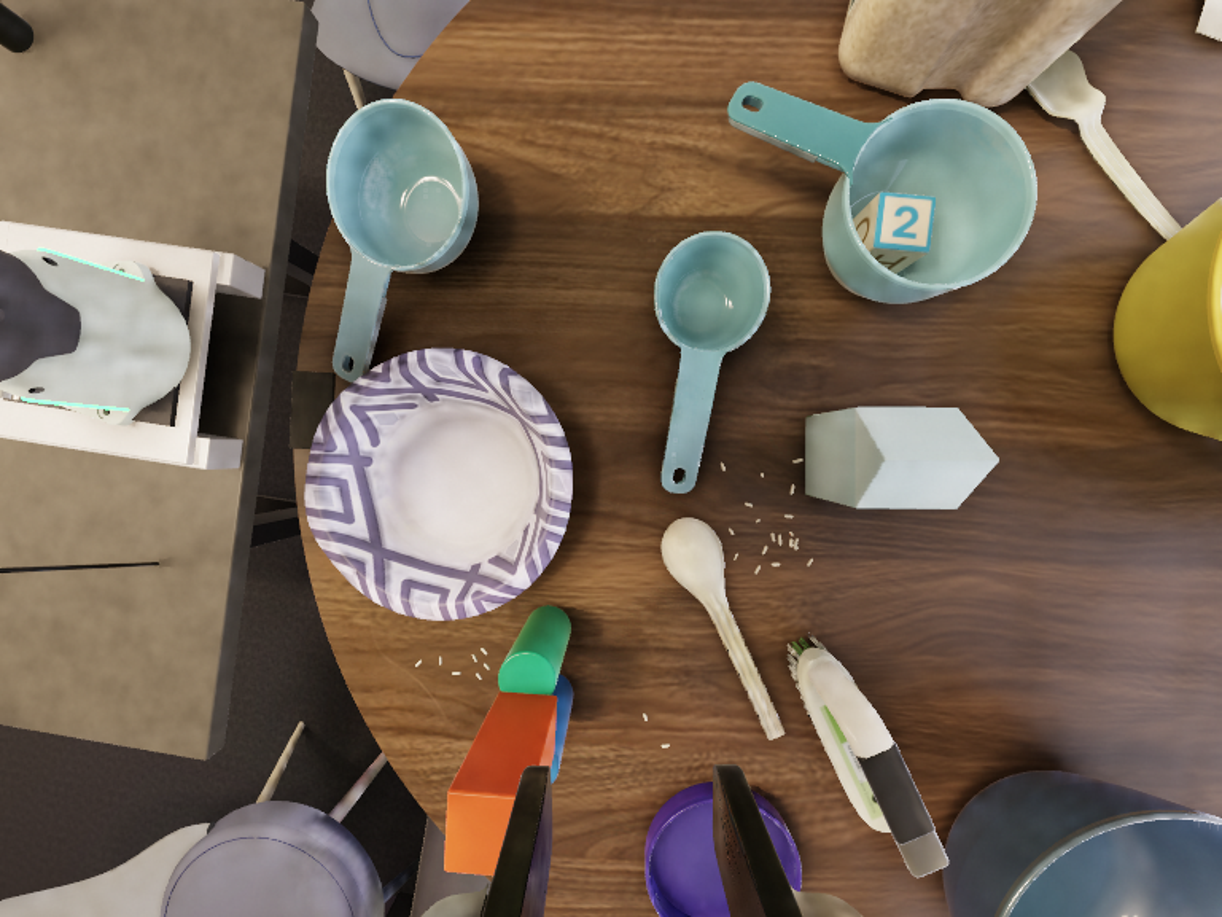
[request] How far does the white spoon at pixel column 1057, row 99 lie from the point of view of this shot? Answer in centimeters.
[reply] ~24.4 cm
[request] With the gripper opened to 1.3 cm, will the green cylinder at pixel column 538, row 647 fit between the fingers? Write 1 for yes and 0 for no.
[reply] 0
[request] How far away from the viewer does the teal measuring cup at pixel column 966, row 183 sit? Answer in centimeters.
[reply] ~21.9 cm
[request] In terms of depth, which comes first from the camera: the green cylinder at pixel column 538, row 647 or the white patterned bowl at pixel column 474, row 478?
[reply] The green cylinder
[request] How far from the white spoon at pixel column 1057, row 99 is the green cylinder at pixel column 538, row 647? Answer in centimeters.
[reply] ~44.2 cm
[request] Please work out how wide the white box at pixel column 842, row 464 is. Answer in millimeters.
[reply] ~49 mm
